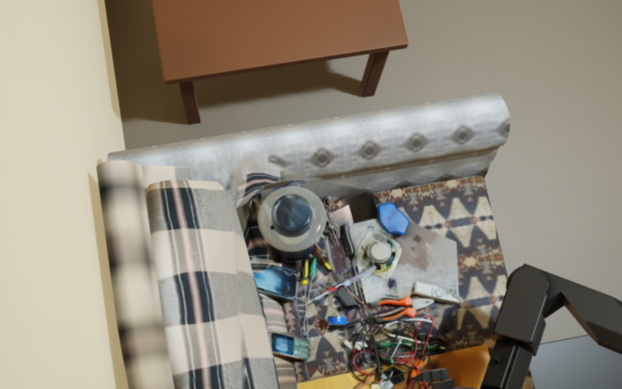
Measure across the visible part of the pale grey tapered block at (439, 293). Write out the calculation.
Physical span ~ 12.1 cm
Edge pixels: (414, 285), (460, 300)
Apparent span = sqrt((460 - 414)**2 + (300 - 285)**2) = 48 px
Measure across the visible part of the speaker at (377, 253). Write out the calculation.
Physical span ~ 10.5 cm
Edge pixels: (359, 245), (397, 263)
Apparent span = sqrt((397 - 359)**2 + (263 - 245)**2) = 42 px
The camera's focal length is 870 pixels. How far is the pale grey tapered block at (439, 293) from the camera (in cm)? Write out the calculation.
Distance = focal length * physical span / apparent span = 870 * 12.1 / 48 = 219.3 cm
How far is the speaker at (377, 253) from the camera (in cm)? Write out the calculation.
Distance = focal length * physical span / apparent span = 870 * 10.5 / 42 = 217.5 cm
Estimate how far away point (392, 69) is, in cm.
276.0
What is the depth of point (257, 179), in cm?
196.6
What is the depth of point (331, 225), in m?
2.167
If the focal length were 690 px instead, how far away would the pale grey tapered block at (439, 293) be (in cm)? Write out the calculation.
Distance = focal length * physical span / apparent span = 690 * 12.1 / 48 = 173.9 cm
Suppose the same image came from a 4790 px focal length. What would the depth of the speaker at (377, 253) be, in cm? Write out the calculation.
Distance = focal length * physical span / apparent span = 4790 * 10.5 / 42 = 1197.5 cm
